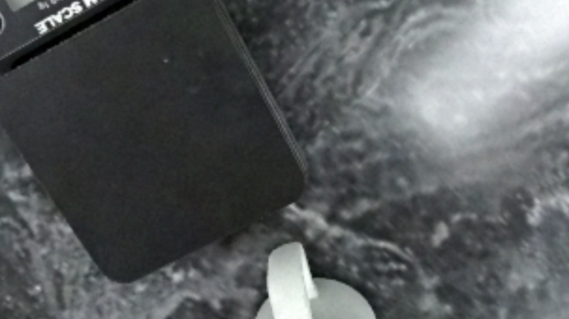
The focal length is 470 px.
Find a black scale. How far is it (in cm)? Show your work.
Pixel: (59, 32)
Edge pixels: (6, 132), (228, 13)
Size in the image = sqrt((228 - 6)^2 + (132 - 13)^2) = 252 px
True size: about 13.0 cm
Depth = focal length * true size / size in the image = 470 * 13.0 / 252 = 24.2 cm
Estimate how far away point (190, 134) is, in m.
0.241
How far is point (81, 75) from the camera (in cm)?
23.3
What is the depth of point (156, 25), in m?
0.228
